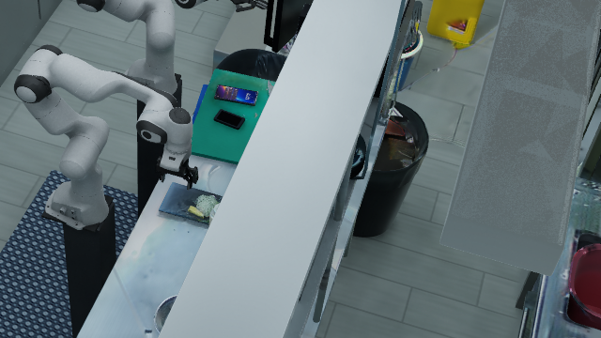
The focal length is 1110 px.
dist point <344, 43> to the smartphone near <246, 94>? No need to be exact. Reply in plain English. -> 1.2 m
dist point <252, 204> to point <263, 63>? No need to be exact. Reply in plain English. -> 2.3 m
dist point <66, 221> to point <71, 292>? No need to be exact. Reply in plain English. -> 0.5 m
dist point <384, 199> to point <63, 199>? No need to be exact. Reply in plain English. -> 1.6 m
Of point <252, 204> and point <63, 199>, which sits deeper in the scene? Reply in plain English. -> Point <63, 199> sits farther back.
